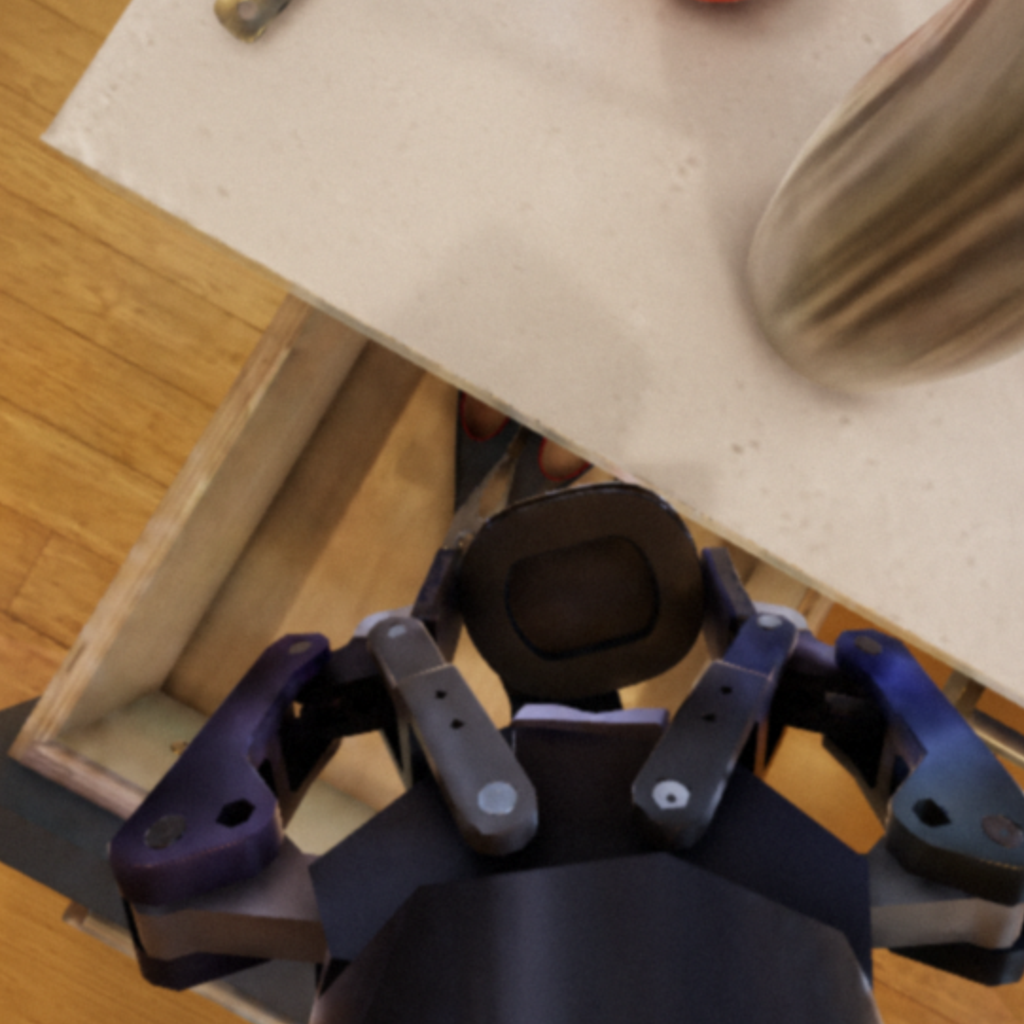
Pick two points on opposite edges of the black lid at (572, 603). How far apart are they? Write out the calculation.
True size: about 6.3 cm
Edges: (467, 630), (702, 572)
Size in pixels = sqrt((702 - 467)^2 + (630 - 572)^2) = 242 px
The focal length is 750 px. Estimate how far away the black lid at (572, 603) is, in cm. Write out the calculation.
Depth = focal length * true size / size in pixels = 750 * 6.3 / 242 = 19.5 cm
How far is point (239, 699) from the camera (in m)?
0.139
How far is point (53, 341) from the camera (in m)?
1.132
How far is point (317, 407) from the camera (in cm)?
38.5
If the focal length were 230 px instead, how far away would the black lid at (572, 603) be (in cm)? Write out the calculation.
Depth = focal length * true size / size in pixels = 230 * 6.3 / 242 = 6.0 cm
